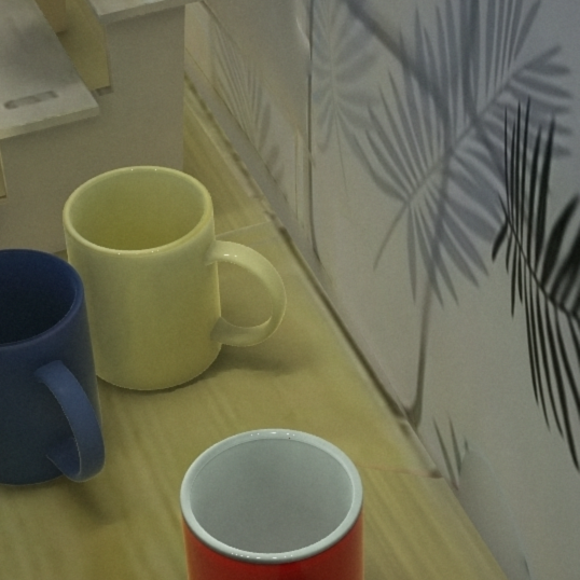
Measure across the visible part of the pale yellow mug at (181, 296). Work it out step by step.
Physical size ≈ 11.7 cm
Endpoints: (149, 166), (200, 372)
Size in the image = sqrt((200 - 149)^2 + (372 - 166)^2) = 212 px
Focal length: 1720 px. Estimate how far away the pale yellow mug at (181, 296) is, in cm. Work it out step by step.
Distance = focal length * physical size / size in the image = 1720 * 11.7 / 212 = 94.9 cm
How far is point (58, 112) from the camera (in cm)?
96.8
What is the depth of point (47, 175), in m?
1.011
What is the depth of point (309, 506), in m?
0.800
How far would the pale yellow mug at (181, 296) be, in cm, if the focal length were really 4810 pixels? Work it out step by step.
Distance = focal length * physical size / size in the image = 4810 * 11.7 / 212 = 265.5 cm
